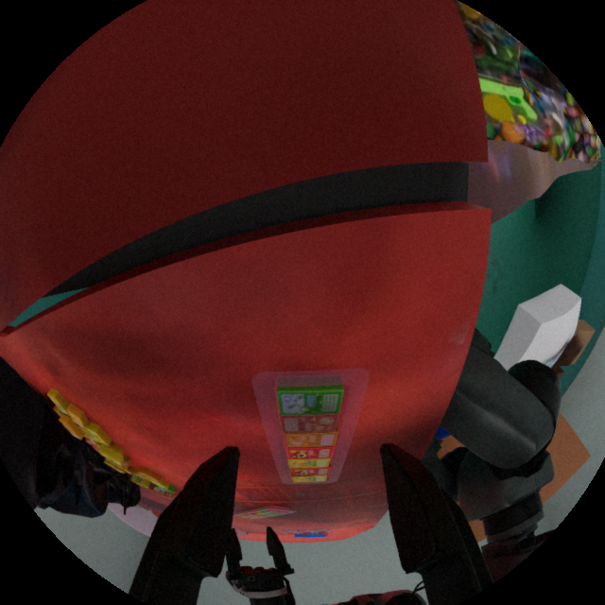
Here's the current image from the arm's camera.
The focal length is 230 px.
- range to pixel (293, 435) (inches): 3.9
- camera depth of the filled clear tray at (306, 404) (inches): 3.4
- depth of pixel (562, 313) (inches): 26.6
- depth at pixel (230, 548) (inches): 7.0
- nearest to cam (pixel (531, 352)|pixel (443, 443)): pixel (443, 443)
